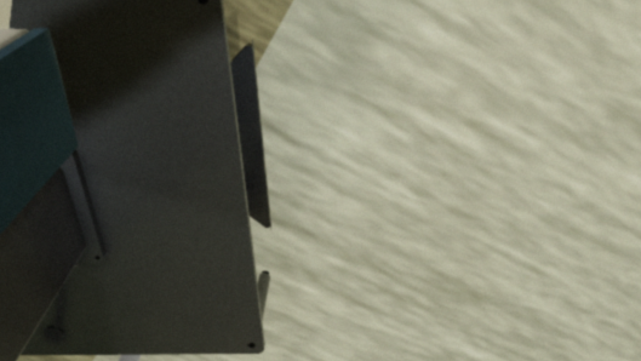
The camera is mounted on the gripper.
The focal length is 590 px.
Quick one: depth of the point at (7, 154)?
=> 81 mm
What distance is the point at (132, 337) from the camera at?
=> 916 mm
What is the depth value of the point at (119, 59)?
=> 669 mm
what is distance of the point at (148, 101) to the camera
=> 695 mm
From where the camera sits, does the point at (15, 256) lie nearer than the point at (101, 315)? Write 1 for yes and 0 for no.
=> 1
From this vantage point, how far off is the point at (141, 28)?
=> 648 mm
